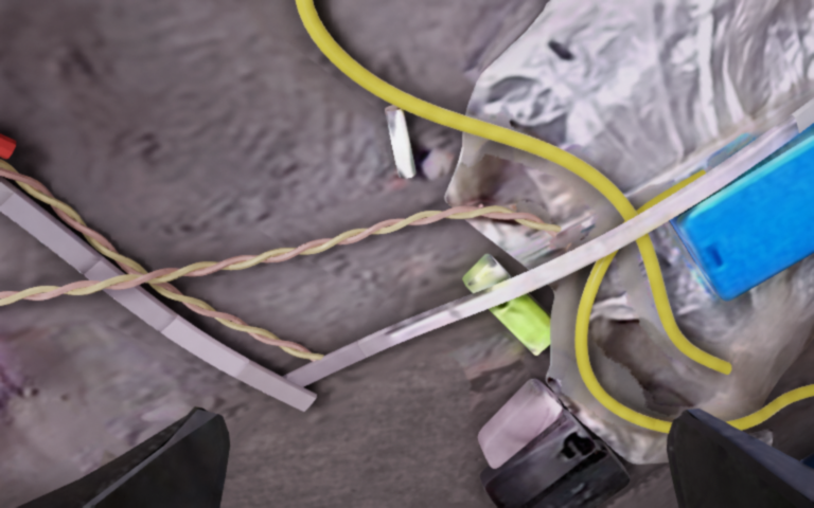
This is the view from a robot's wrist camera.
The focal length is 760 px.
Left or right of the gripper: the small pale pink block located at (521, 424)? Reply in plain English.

My answer: right.

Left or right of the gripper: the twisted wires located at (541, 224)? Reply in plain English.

My answer: right.

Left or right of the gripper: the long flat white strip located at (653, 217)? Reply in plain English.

My answer: right.

